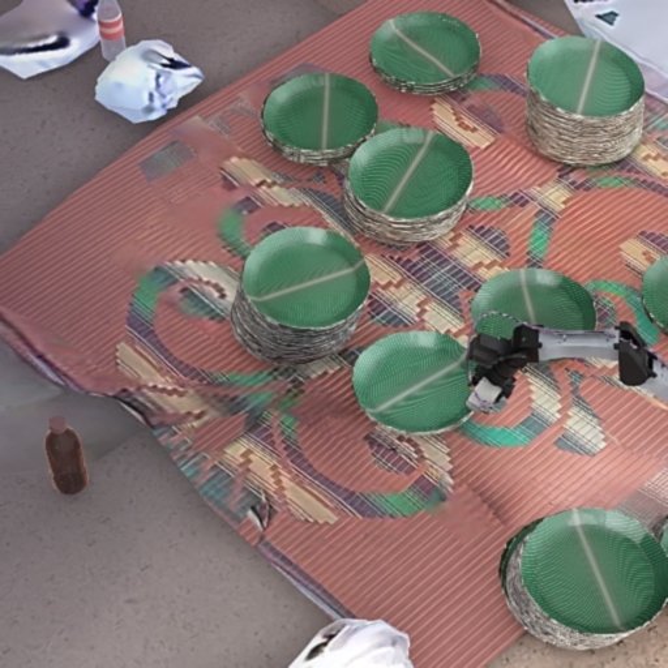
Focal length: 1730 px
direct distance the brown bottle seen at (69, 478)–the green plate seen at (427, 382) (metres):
0.9
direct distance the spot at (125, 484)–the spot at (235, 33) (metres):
1.6
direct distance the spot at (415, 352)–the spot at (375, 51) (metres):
1.1
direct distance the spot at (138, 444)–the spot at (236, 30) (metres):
1.5
